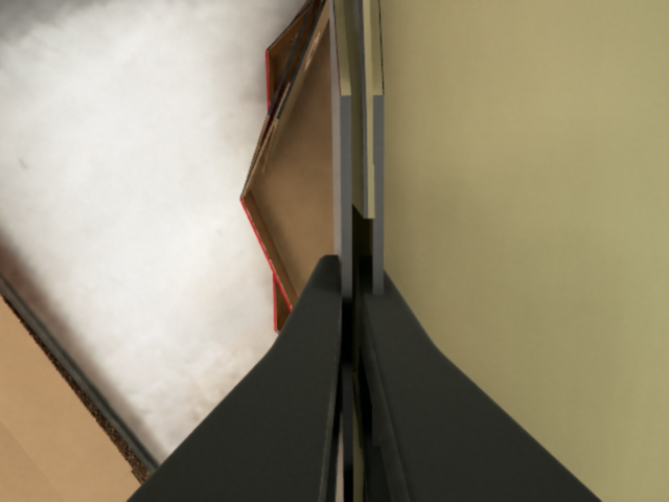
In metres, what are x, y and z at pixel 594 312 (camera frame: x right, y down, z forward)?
(0.054, 0.013, 0.140)

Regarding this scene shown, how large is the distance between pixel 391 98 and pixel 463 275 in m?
0.04

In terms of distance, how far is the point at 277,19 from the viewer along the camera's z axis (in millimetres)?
369

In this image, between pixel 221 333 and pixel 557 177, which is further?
pixel 221 333

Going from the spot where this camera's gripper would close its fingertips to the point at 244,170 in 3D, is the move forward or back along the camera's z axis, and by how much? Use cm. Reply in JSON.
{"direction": "forward", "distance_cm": 26.5}

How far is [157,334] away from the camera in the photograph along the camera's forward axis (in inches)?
15.43

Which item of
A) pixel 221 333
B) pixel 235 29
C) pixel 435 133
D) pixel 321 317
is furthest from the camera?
pixel 221 333

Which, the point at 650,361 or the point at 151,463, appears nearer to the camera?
the point at 650,361

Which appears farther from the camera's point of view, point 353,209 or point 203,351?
point 203,351

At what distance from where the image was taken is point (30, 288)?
380 millimetres

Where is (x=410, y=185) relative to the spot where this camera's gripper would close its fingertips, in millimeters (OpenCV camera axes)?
(12, -18, 15)

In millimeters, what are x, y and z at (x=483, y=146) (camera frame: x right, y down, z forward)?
(29, -20, 130)

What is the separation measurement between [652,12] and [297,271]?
0.24 m

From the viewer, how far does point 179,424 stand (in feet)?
1.32

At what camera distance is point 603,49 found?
0.421 feet

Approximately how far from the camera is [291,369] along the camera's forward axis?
0.07 m

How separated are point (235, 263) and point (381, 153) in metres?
0.31

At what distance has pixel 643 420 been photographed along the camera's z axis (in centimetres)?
14.6

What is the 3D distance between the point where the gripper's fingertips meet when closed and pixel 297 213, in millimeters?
230

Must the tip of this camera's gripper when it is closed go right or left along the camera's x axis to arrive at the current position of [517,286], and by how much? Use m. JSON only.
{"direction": "right", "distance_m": 0.035}

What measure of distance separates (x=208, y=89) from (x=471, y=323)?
0.899 ft

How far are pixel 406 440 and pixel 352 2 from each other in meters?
0.06

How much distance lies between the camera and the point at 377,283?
9.4 cm

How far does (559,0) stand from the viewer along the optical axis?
12.6cm

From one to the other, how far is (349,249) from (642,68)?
77mm

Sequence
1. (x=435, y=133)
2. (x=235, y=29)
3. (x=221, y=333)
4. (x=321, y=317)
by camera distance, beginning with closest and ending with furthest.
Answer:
(x=321, y=317) → (x=435, y=133) → (x=235, y=29) → (x=221, y=333)

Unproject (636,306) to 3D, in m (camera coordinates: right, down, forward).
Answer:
(0.063, 0.012, 0.140)
